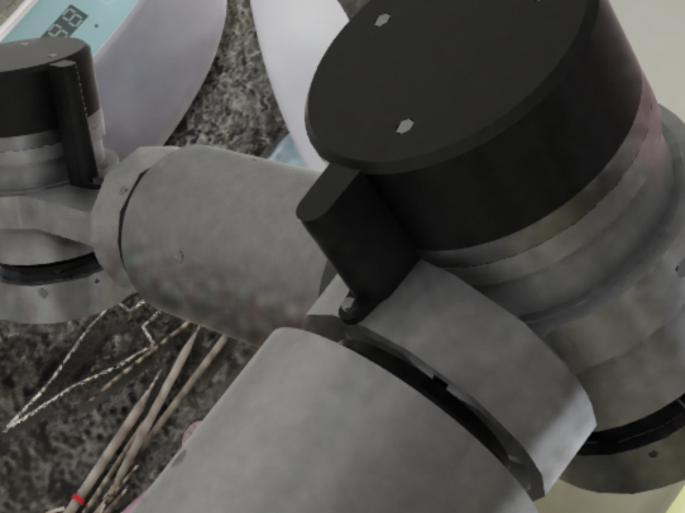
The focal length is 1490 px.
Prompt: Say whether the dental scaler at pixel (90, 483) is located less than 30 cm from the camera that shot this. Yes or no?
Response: no

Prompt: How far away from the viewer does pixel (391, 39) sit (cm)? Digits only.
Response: 36.0

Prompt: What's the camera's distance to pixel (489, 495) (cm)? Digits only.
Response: 33.3

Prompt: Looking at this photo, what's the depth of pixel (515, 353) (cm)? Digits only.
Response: 34.1

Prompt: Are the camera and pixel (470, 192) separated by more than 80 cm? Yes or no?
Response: no

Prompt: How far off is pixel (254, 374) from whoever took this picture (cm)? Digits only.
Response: 35.0

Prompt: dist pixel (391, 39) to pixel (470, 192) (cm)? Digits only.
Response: 5.1

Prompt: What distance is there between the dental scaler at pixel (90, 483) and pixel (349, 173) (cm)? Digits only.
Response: 54.3

